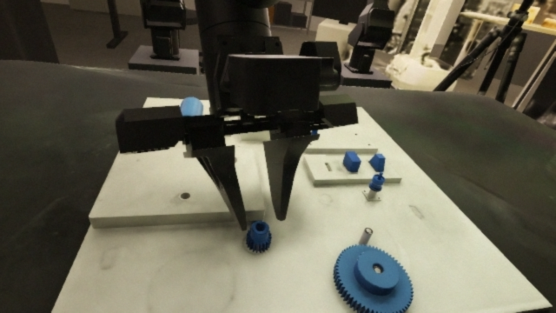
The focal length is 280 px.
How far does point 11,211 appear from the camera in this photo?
25.0 cm

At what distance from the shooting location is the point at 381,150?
1.360 feet

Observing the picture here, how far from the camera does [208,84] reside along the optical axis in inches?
8.45

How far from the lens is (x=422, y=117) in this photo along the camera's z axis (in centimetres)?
55.6

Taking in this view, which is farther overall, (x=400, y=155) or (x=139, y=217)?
(x=400, y=155)

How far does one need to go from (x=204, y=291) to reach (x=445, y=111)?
1.977 ft

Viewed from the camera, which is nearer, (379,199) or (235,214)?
(235,214)

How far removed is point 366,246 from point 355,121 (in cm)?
11.2

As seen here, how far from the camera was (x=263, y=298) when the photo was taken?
0.21m

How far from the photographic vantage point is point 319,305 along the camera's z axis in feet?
0.69

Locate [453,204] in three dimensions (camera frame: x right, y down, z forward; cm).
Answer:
(20.8, 5.7, 33.2)

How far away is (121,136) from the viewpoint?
168 mm

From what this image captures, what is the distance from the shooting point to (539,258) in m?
0.29

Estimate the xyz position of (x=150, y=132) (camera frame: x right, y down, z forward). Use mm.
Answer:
(-78, -15, 172)

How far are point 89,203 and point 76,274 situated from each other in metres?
0.08

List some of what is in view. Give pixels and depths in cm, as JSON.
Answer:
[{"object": "small blue gear", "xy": [260, 239], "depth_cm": 23.6}, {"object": "light stand", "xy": [515, 24], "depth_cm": 68.6}]

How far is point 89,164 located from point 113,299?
0.584ft

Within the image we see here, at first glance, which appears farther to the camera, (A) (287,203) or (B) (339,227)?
(B) (339,227)
